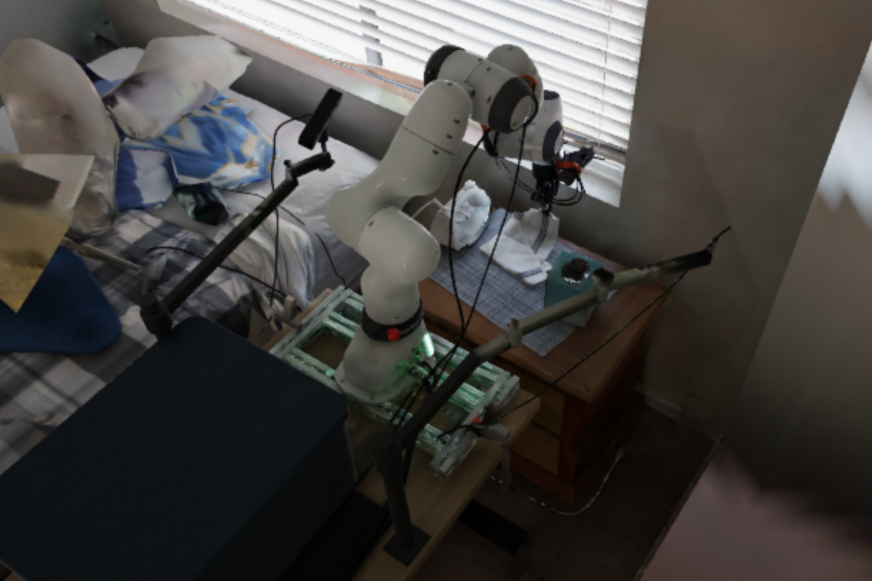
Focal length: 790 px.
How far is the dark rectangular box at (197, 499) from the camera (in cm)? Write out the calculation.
Actual span ~ 44.4 cm
Edge pixels: (82, 405), (284, 570)
Apparent span = sqrt((284 - 82)**2 + (570 - 405)**2) = 261 px
Depth = focal length * actual span / apparent span = 790 * 44.4 / 261 = 134.4 cm
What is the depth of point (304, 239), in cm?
212.9
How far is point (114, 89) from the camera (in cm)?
219.9
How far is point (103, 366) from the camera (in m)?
1.813
